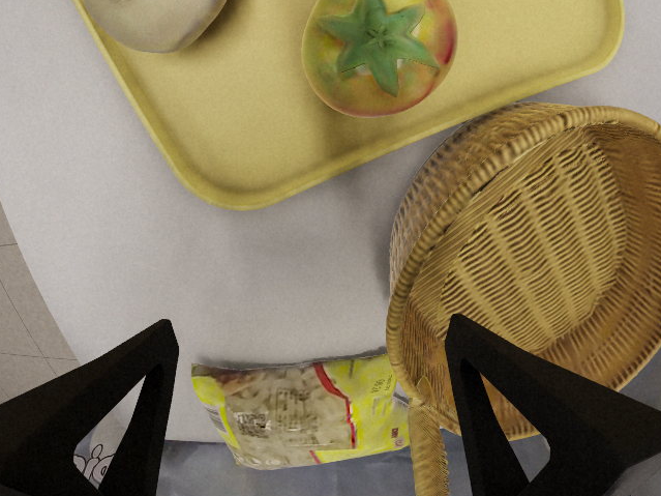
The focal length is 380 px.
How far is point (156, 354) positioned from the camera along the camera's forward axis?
0.318 ft

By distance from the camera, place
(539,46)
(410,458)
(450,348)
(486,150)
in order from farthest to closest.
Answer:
(410,458)
(539,46)
(486,150)
(450,348)

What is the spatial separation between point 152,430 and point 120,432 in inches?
16.41

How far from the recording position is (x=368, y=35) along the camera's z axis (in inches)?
5.10

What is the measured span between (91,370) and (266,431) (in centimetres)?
23.1

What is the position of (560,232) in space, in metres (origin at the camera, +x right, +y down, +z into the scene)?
(0.172, -0.012, 0.245)

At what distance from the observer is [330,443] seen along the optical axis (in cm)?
28.2

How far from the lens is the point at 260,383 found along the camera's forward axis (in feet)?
0.94

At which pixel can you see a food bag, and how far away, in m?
[339,408], 0.266 m

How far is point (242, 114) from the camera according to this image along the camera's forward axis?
0.650ft

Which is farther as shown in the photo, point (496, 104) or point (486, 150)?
point (496, 104)

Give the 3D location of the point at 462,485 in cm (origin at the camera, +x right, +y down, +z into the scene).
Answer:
(16.5, 28.5, 37.3)

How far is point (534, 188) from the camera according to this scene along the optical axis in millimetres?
224

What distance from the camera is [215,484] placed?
0.34 meters

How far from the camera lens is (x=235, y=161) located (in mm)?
212

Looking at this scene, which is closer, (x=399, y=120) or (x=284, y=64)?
(x=284, y=64)

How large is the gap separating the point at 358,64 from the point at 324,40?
1.7 centimetres

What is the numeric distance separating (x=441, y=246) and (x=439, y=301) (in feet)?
0.16
